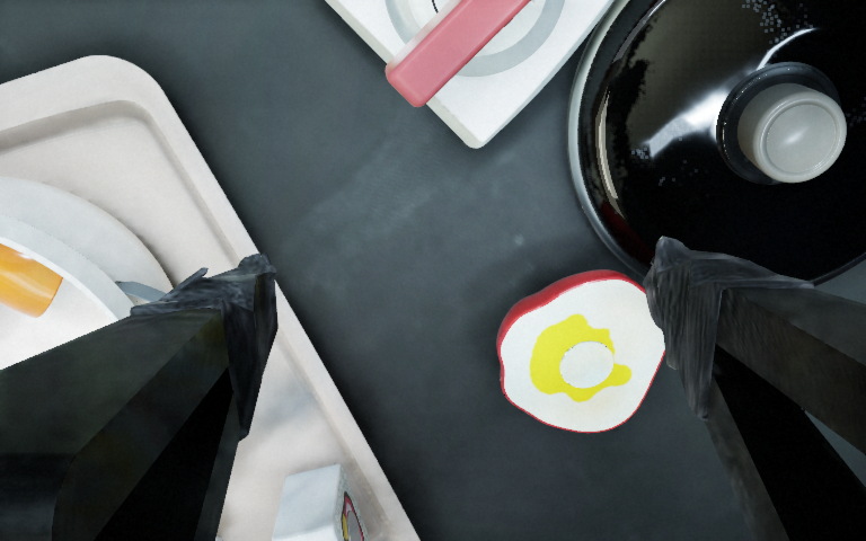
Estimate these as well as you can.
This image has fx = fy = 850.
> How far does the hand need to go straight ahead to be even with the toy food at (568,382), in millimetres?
74
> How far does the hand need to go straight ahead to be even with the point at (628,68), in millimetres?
108
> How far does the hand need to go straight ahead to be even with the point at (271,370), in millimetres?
96
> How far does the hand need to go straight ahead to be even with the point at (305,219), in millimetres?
110
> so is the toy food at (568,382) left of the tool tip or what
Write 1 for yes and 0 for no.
0
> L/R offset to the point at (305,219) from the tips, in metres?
0.042 left
